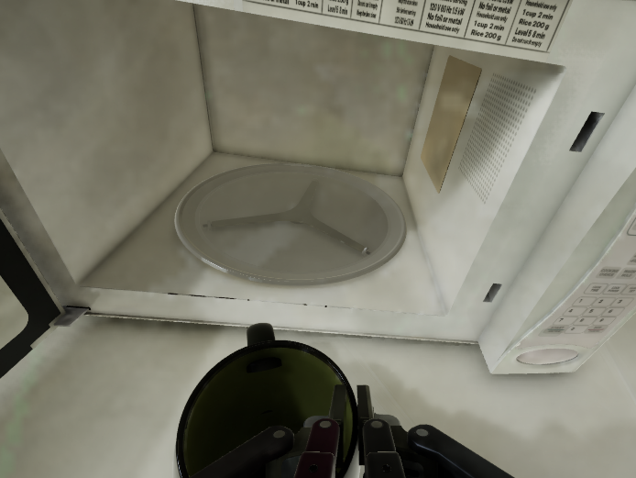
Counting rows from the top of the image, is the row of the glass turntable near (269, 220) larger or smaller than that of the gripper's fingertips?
Smaller.
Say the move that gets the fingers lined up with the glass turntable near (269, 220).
Left 10.8 cm and up 11.8 cm.
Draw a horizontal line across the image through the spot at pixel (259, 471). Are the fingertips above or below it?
Above.
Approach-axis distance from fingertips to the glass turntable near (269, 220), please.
22.4 cm.
